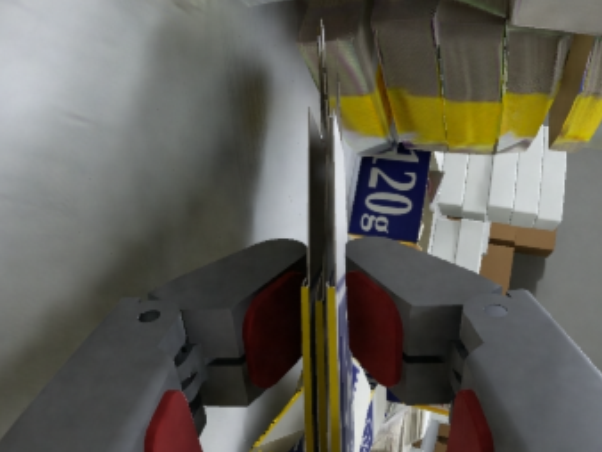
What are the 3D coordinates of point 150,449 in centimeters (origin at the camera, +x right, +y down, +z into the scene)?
(-2.8, 4.1, 7.7)

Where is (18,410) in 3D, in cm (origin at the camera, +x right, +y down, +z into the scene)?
(-10.0, 6.2, 13.4)

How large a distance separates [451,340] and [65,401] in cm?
9.2

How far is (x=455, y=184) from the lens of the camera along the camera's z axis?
3.355ft

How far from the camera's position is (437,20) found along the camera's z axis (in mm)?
239

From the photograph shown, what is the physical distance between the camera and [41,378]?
145 millimetres

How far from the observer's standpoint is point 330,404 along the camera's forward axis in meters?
0.094

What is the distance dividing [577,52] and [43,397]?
0.339 m

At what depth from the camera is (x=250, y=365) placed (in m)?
0.124

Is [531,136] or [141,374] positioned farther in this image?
[531,136]

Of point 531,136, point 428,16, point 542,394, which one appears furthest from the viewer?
point 531,136

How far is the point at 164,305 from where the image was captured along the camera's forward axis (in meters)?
0.116

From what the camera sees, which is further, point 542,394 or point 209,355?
point 209,355

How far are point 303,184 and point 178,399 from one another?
257 millimetres

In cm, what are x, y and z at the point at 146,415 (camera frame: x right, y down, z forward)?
(-3.0, 3.5, 8.1)

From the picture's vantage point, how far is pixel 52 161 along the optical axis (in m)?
0.142

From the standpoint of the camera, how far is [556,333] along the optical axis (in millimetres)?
91

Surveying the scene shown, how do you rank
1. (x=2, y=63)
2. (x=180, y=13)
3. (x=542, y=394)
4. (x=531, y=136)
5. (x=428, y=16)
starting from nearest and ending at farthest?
(x=542, y=394) → (x=2, y=63) → (x=180, y=13) → (x=428, y=16) → (x=531, y=136)

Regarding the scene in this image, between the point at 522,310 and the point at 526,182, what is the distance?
0.978 metres

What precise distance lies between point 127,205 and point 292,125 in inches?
6.09

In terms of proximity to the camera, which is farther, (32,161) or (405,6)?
(405,6)

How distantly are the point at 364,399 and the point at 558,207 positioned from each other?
2.571ft

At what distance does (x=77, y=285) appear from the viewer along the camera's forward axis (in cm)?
15.9
